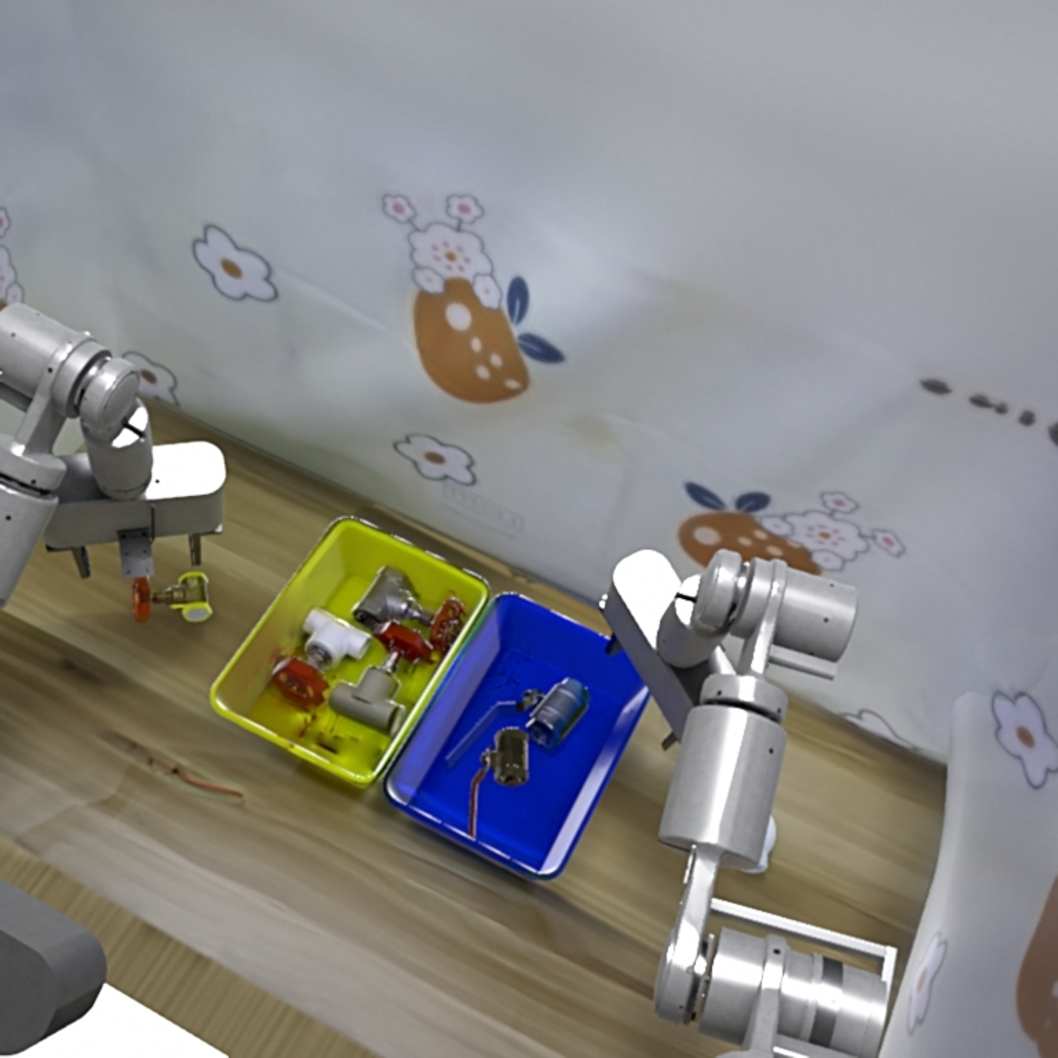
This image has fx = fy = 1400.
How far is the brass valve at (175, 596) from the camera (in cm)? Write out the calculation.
True size ≈ 7.3 cm
Edge pixels: (132, 597), (206, 596)
Size in pixels = √((206 - 132)² + (597 - 596)²) = 74 px
Distance = focal length × true size / size in pixels = 1400 × 7.3 / 74 = 138.1 cm
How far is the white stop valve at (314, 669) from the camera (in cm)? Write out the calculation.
True size ≈ 9.4 cm
Edge pixels: (294, 702), (344, 622)
Size in pixels = √((344 - 294)² + (702 - 622)²) = 94 px
Distance = focal length × true size / size in pixels = 1400 × 9.4 / 94 = 140.0 cm
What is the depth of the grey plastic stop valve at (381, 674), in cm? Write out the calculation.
True size ≈ 10.6 cm
Edge pixels: (359, 724), (403, 625)
Size in pixels = √((403 - 359)² + (724 - 625)²) = 108 px
Distance = focal length × true size / size in pixels = 1400 × 10.6 / 108 = 137.4 cm
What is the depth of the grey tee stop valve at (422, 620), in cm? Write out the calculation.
True size ≈ 10.2 cm
Edge pixels: (367, 591), (455, 637)
Size in pixels = √((455 - 367)² + (637 - 591)²) = 99 px
Distance = focal length × true size / size in pixels = 1400 × 10.2 / 99 = 144.2 cm
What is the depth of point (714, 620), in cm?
100.0
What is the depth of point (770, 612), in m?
0.985
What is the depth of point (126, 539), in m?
1.231
